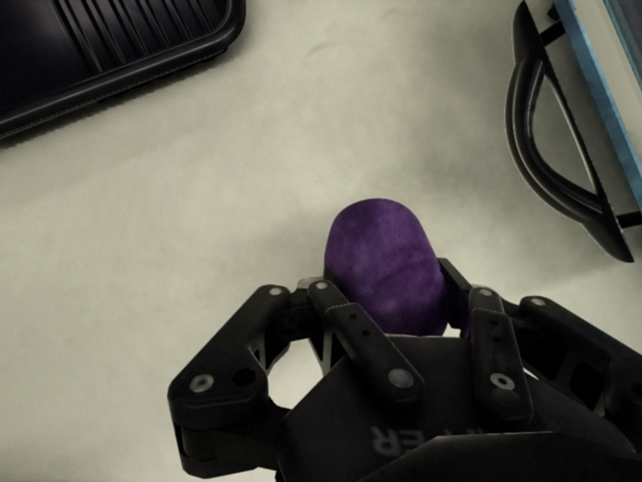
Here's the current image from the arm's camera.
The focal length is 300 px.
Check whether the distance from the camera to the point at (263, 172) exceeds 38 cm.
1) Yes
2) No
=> 2)
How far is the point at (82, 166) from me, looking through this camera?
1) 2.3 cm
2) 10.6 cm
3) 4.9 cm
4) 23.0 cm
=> 4)
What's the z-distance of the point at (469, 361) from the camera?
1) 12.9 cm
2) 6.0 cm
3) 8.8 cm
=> 3)
